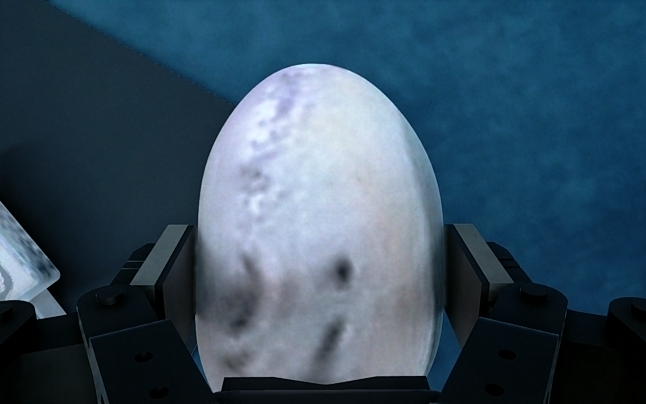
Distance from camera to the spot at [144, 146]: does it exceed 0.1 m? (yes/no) Yes
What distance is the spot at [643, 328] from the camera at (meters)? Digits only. 0.100
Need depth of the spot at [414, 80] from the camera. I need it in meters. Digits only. 0.214
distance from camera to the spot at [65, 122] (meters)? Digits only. 0.208
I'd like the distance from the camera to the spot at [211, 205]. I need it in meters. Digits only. 0.141
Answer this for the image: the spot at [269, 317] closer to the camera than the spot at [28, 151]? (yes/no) Yes
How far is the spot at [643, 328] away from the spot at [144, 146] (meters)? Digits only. 0.165
